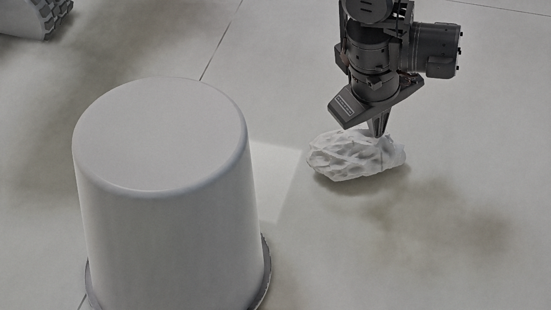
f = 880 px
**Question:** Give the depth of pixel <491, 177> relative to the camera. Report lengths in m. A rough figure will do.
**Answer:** around 1.2 m

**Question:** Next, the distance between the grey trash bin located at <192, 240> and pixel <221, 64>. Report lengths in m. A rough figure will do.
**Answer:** around 0.5 m

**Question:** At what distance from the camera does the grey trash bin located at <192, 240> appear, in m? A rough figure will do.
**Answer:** around 0.9 m

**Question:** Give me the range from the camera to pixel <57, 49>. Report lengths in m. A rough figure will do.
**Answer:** around 1.4 m

